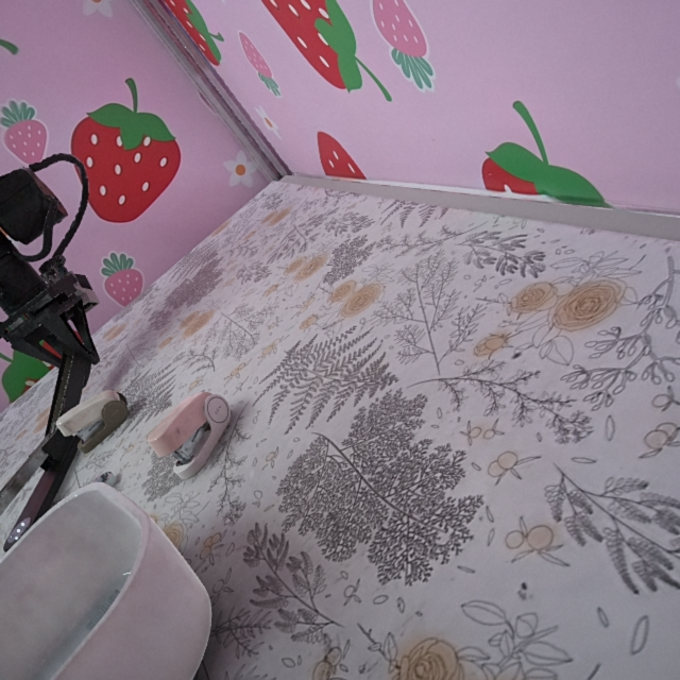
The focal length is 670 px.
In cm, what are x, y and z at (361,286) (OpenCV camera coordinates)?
(1.8, -4.5, 55.9)

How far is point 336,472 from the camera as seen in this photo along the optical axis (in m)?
0.381

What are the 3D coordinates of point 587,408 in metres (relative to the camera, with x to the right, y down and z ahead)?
(0.111, 0.031, 0.299)

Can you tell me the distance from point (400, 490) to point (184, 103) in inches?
37.65

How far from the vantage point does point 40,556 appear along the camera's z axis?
1.355 ft

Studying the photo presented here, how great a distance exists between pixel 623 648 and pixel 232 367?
43.9cm

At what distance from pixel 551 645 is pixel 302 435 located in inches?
9.19

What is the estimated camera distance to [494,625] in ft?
0.808

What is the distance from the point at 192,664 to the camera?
12.35 inches

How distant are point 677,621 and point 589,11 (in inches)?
11.72

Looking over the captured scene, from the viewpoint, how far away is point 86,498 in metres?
0.408

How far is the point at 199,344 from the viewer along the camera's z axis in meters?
0.709

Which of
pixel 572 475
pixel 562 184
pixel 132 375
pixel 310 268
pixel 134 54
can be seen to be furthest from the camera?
pixel 134 54

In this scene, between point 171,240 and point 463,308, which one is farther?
point 171,240

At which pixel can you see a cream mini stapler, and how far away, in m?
(99, 409), 0.660 m

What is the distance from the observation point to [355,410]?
418 millimetres

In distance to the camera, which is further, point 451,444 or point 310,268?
point 310,268

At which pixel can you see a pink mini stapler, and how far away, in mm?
(197, 412), 499 mm

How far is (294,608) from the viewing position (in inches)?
12.52
